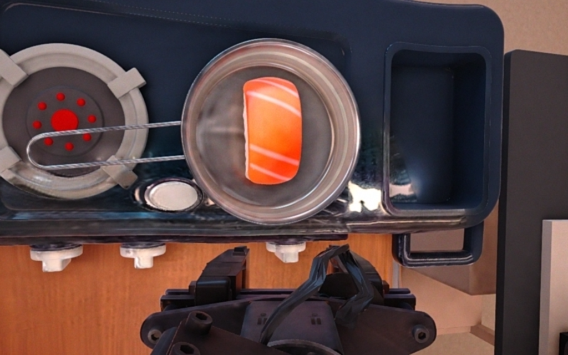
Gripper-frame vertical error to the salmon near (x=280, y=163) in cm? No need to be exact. up by 5
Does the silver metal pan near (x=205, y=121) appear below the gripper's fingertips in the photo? no
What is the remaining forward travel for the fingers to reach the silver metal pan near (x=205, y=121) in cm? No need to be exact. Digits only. 3
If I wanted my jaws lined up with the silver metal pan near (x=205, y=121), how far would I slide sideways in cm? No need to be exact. left by 5
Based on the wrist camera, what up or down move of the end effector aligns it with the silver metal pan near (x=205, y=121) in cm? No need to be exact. up by 8
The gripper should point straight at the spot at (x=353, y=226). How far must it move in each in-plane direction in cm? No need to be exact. right by 4; up by 1
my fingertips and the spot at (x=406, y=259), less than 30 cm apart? yes
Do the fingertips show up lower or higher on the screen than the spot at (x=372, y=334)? higher
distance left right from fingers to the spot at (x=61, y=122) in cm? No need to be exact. left by 12
